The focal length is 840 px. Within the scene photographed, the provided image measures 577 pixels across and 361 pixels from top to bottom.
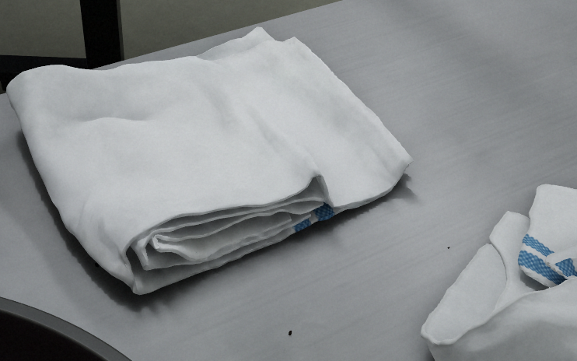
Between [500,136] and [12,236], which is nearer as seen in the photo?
[12,236]

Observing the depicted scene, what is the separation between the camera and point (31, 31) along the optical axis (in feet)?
7.18

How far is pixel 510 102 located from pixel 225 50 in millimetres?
190

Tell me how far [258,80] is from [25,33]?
180.8 centimetres

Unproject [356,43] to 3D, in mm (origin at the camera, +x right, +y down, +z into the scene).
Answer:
(47, -95, 586)

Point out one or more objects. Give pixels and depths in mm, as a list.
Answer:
- white folded towel (169, 152): 444 mm

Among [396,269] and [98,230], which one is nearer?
[98,230]

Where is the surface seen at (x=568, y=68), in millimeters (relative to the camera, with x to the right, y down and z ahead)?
(195, -78, 584)

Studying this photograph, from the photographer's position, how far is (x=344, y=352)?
0.39m

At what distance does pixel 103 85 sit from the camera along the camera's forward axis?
0.48 m

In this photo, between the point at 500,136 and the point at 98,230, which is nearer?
the point at 98,230

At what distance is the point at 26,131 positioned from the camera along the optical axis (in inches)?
17.70

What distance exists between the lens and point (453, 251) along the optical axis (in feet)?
1.47

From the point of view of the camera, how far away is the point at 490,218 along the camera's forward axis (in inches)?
18.40

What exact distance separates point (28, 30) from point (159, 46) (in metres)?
0.34

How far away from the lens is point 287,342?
39.6 cm

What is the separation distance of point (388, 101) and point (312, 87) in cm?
5.5

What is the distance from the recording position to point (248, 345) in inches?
15.48
